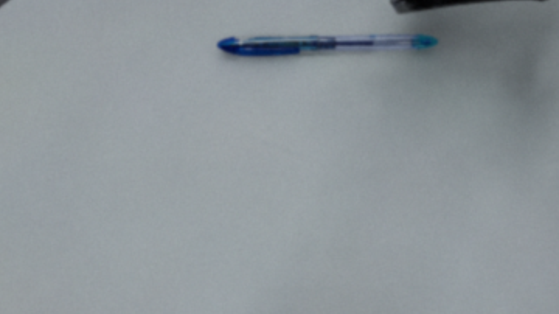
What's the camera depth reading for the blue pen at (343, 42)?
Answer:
13.3 in.
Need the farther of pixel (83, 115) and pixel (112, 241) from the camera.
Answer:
Pixel (83, 115).
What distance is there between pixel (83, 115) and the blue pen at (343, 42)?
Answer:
6.7 in.
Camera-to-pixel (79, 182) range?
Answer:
11.0 in.
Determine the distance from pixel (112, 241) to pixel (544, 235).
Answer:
9.1 in.
